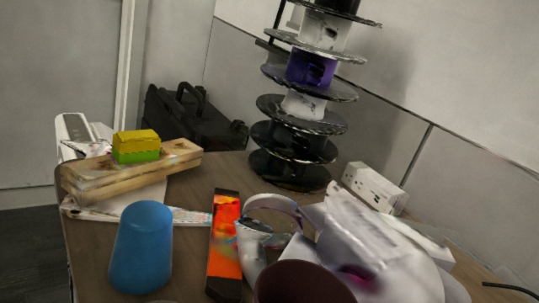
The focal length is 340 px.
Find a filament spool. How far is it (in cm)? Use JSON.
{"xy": [284, 176], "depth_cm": 72.3}
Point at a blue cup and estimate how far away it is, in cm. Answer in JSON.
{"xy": [139, 220], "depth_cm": 36.7}
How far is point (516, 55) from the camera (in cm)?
57.1
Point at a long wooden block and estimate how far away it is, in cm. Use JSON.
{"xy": [77, 180], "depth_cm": 46.4}
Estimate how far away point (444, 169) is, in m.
0.680
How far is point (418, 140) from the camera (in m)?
0.722
